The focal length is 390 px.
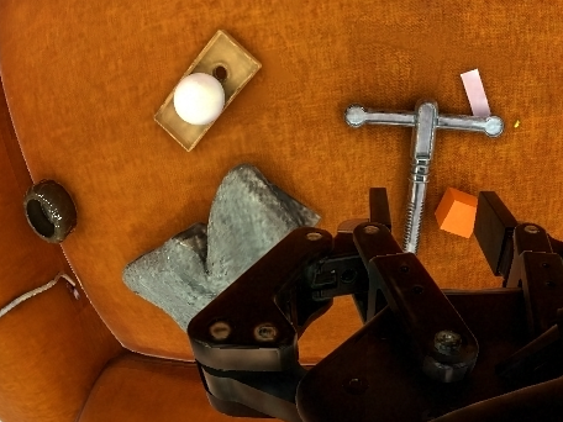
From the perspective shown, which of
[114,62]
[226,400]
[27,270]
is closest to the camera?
[226,400]

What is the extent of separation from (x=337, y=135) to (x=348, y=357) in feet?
0.717

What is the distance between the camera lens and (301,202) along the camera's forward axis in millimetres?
306

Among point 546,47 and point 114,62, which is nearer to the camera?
point 546,47

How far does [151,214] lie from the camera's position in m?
0.338

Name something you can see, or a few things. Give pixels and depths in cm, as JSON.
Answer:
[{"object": "small white paper strip", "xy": [480, 104], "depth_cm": 23.9}, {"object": "orange cube", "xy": [458, 221], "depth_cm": 25.9}, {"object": "white egg-shaped ball", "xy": [190, 103], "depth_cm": 24.4}]

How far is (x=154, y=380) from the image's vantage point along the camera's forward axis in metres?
0.413

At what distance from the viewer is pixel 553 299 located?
7.3 centimetres

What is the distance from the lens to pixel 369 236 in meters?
0.116

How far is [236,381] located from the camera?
80 mm

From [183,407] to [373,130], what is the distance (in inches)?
13.21

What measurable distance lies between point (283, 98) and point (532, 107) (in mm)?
187

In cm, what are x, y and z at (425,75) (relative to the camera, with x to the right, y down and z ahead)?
(9.8, -9.3, 24.3)

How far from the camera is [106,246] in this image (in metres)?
0.372

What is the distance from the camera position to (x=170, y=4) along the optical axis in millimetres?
255

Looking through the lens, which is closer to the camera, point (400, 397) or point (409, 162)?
point (400, 397)

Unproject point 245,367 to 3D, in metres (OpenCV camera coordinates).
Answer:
(-0.009, 0.034, 0.080)
